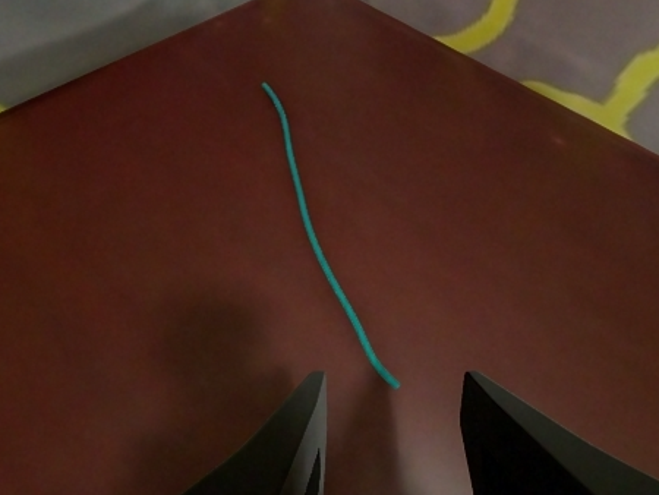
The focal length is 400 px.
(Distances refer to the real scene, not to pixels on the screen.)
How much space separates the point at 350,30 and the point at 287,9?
4.7 cm

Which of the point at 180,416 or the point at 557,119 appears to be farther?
the point at 557,119

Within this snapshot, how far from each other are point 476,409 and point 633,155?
201 mm

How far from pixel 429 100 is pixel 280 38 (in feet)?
0.338

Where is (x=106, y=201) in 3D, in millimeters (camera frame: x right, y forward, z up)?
(-96, 181, 21)

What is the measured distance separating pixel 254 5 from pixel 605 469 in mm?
304

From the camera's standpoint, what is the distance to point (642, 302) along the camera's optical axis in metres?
0.156

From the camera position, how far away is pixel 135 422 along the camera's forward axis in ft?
0.441

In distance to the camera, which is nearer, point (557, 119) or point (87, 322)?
point (87, 322)

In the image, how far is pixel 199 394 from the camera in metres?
0.139

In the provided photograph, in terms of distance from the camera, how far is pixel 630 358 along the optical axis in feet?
0.473

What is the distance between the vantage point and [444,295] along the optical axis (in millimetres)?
158

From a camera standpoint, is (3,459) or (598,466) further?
(3,459)

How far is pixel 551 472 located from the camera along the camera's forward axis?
0.155ft

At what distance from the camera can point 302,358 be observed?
14.5 cm

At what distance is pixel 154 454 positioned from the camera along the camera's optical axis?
0.426 feet

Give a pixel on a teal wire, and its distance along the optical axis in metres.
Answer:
[356,325], 0.148 metres

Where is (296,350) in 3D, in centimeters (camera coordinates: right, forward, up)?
(-1.1, 14.6, -3.7)
